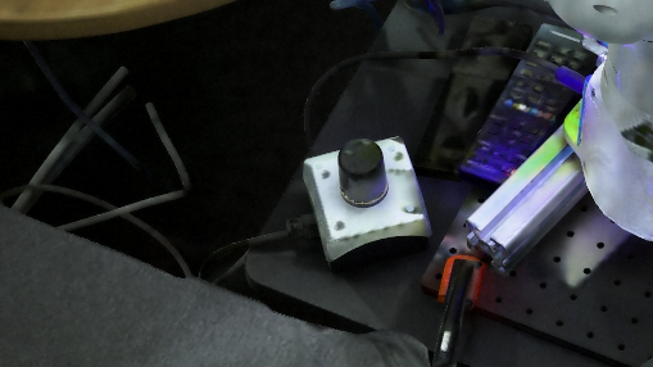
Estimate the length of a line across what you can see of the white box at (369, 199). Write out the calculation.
Physical size ≈ 10.7 cm
Edges: (287, 221), (419, 187)
Apparent size = √((419 - 287)² + (221 - 187)²) = 136 px
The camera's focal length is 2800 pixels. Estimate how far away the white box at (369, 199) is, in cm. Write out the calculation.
Depth = focal length · physical size / apparent size = 2800 · 10.7 / 136 = 220.3 cm
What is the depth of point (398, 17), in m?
2.30
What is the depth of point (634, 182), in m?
2.06
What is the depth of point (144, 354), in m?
2.14
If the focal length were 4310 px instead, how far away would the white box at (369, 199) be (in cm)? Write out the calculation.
Depth = focal length · physical size / apparent size = 4310 · 10.7 / 136 = 339.1 cm
